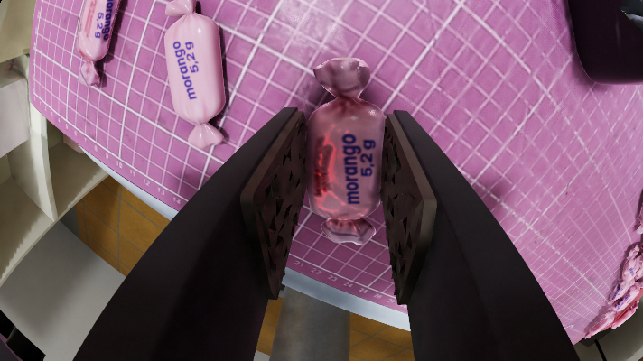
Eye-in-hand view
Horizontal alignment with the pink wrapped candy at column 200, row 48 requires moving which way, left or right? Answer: Looks like left.
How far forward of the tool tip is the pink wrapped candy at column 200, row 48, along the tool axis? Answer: 8 mm forward.
